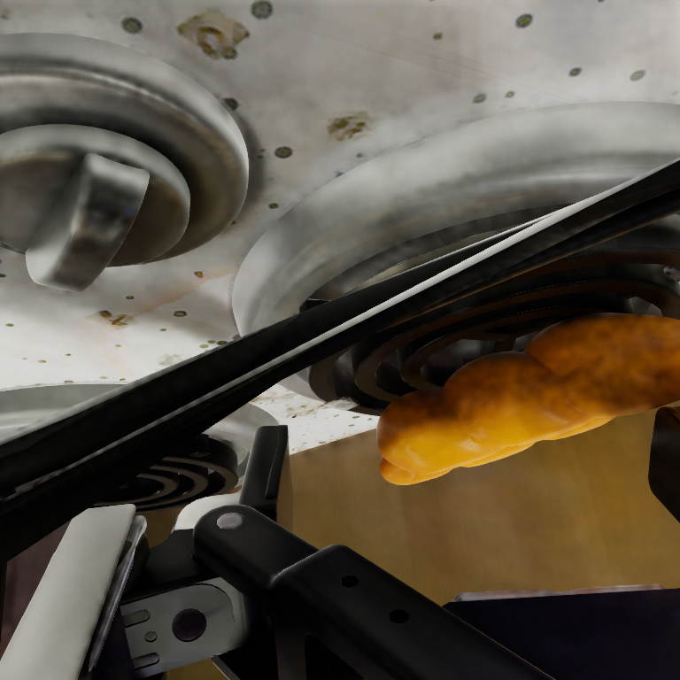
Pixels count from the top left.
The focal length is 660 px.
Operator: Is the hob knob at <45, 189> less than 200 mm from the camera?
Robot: Yes.
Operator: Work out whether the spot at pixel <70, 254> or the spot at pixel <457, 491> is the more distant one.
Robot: spot at pixel <457, 491>
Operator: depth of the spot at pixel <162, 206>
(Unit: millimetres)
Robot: 107
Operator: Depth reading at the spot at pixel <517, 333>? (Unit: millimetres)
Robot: 167
